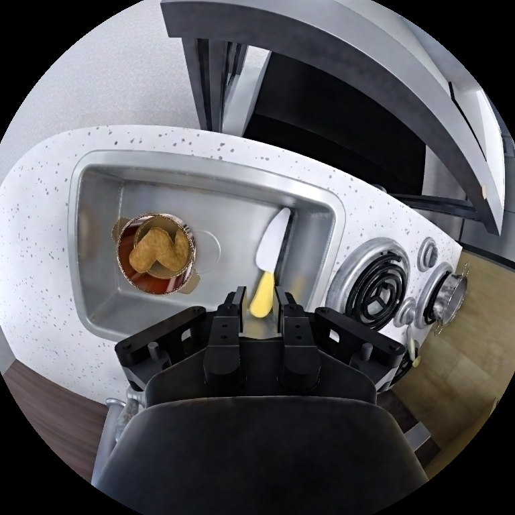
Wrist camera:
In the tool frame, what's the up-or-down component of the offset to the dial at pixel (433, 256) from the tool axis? Should be 0.027 m up.
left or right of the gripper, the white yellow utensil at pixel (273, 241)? The white yellow utensil at pixel (273, 241)? right.
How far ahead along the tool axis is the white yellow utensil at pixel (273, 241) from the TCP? 0.078 m along the approach axis.
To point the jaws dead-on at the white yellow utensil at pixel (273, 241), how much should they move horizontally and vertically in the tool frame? Go 0.016 m right and 0.038 m up.
